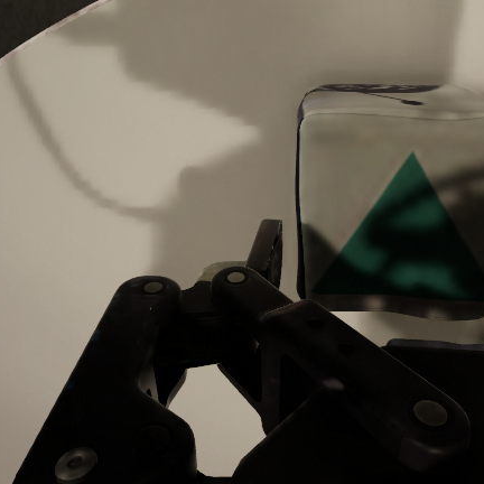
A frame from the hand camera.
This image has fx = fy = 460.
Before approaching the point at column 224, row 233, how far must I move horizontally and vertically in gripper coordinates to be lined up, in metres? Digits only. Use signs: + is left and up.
(+0.083, -0.039)
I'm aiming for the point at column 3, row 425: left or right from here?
left
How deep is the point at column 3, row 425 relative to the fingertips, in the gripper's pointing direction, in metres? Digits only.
0.079
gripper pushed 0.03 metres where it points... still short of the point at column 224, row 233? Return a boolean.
true
